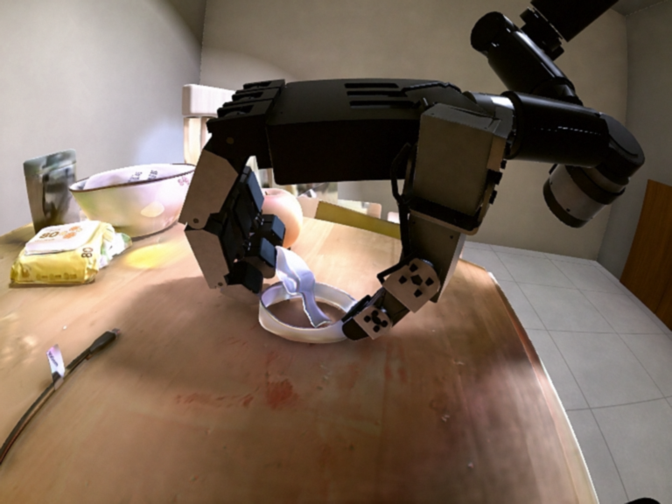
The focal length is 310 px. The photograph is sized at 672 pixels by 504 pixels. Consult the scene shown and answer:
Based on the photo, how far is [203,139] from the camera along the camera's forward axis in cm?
56.6

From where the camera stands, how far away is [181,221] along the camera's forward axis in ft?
0.572

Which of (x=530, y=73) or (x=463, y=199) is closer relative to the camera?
(x=463, y=199)

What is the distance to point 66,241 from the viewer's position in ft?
0.776

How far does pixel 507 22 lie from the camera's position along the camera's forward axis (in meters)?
0.297

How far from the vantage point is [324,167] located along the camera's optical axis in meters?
0.150

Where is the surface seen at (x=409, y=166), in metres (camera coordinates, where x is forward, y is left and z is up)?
(0.129, -0.032, 0.037)

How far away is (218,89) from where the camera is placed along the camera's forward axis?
54.8 centimetres

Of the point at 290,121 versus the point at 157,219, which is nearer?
the point at 290,121

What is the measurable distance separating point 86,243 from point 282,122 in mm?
267

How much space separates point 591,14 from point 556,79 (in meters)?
0.174

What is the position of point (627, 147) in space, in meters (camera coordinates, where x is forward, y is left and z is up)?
(0.165, -0.244, 0.088)

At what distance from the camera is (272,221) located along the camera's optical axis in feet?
0.903

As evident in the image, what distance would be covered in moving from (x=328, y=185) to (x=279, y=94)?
554 millimetres

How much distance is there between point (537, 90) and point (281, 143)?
0.293 metres

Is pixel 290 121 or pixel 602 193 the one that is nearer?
pixel 290 121

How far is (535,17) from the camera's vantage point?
0.907 feet

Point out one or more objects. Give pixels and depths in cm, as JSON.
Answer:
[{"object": "black usb cable", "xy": [93, 349], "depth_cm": 16.1}, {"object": "green white packet", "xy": [118, 248], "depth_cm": 31.8}, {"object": "yellow wipes pack", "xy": [73, 250], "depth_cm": 23.8}]
